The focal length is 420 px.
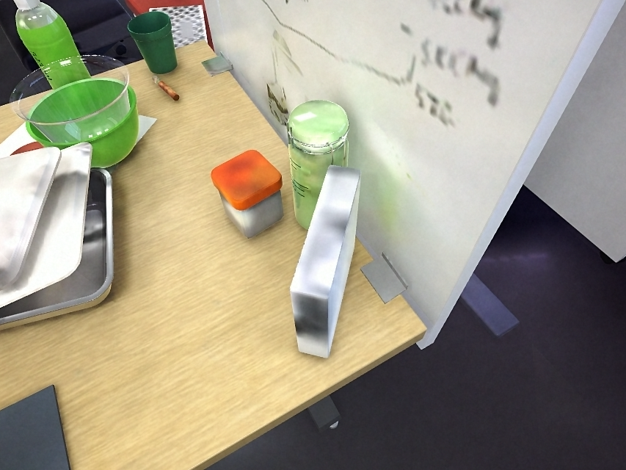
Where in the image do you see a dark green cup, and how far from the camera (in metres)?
(155, 42), 0.748 metres

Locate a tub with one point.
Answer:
(255, 175)

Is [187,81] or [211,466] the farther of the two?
[211,466]

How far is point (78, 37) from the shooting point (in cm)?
157.2

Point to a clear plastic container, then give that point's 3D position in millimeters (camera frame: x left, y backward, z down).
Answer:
[75, 89], at (370, -648, -225)

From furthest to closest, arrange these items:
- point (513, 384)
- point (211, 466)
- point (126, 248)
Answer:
point (513, 384) → point (211, 466) → point (126, 248)

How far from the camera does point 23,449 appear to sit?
420 millimetres

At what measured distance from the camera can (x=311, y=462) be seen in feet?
3.533

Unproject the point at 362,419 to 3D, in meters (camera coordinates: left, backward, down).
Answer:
(-0.132, -1.134, 0.491)

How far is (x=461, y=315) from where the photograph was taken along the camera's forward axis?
1.303m

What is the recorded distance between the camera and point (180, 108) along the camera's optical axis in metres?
0.743

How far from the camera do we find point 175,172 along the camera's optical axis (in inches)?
25.58

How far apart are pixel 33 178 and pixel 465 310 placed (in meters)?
1.188

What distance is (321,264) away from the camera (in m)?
0.374

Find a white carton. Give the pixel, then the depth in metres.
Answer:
[315, 272], 0.369 metres

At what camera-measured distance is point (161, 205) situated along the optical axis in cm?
61.2

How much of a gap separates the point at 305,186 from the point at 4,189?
1.095ft

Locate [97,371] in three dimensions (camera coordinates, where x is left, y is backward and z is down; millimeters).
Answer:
(243, -470, 153)

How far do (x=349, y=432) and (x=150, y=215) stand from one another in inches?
32.26

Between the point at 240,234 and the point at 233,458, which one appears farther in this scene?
the point at 233,458

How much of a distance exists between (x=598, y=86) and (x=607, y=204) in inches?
6.85
